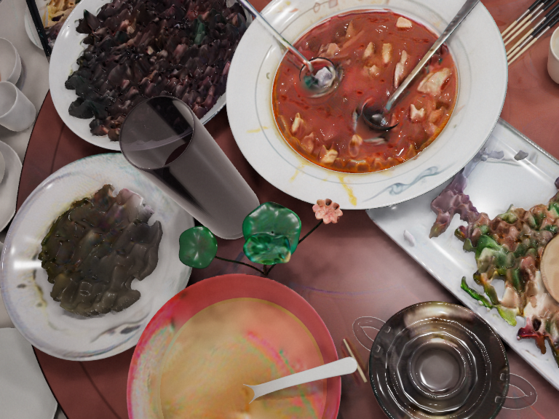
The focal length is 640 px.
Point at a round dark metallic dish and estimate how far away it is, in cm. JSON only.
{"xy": [461, 369], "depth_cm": 77.7}
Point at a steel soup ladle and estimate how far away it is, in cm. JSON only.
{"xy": [450, 30], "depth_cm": 87.6}
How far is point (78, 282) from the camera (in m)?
0.935
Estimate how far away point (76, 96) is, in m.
1.055
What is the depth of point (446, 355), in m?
0.795
